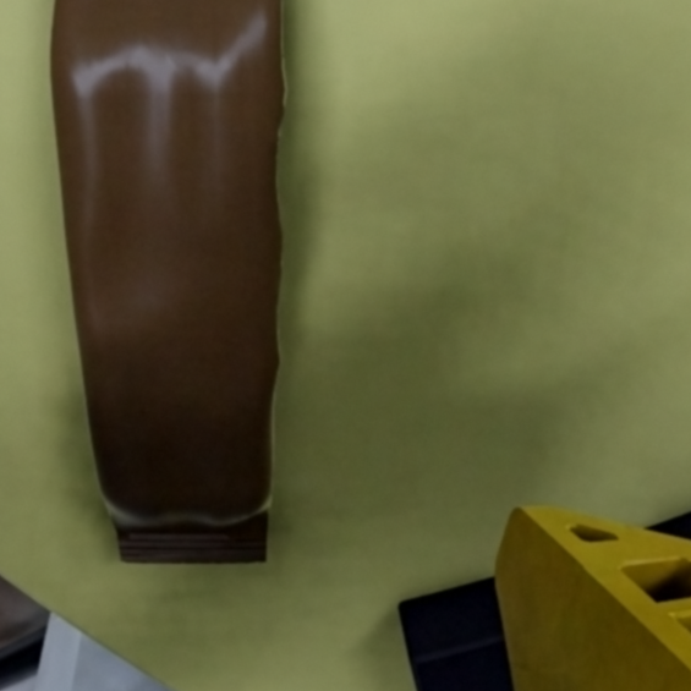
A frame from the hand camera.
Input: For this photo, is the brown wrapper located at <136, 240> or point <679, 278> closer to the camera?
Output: The brown wrapper located at <136, 240>
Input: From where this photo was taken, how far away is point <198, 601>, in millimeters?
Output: 225mm
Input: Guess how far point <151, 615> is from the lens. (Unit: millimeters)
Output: 227mm
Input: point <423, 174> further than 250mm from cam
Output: No
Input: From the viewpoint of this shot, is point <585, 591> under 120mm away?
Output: Yes
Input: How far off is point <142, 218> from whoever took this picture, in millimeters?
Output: 129mm
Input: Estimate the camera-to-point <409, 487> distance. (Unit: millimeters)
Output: 211mm
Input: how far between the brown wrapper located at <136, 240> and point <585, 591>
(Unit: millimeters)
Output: 98mm
